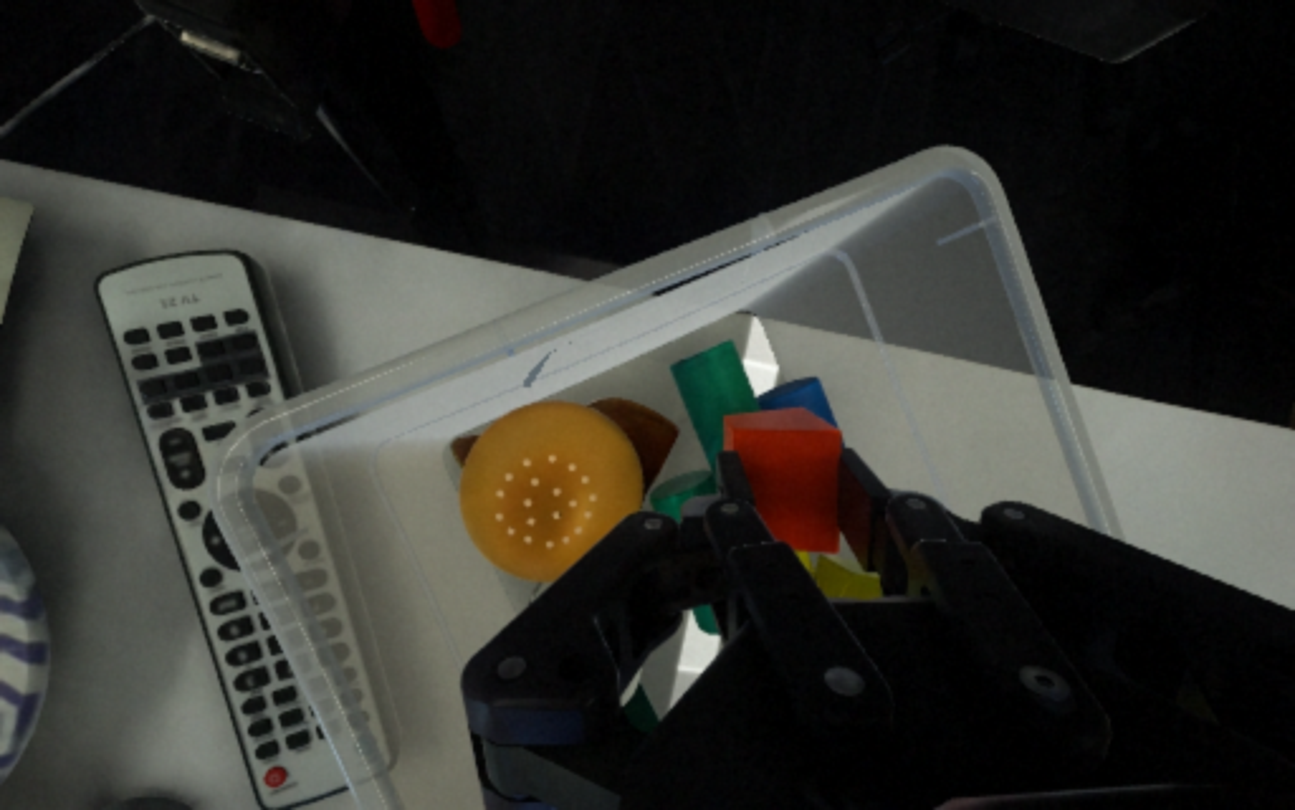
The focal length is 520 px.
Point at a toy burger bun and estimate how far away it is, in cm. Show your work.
Location: (562, 479)
Endpoints: (474, 543), (616, 423)
Size in the image = √((616 - 474)² + (543 - 423)²) = 186 px
True size ≈ 7.1 cm
Distance = focal length · true size / size in the image = 520 · 7.1 / 186 = 19.8 cm
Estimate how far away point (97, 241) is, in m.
0.195
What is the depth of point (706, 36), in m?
1.000
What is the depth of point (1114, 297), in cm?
119.8
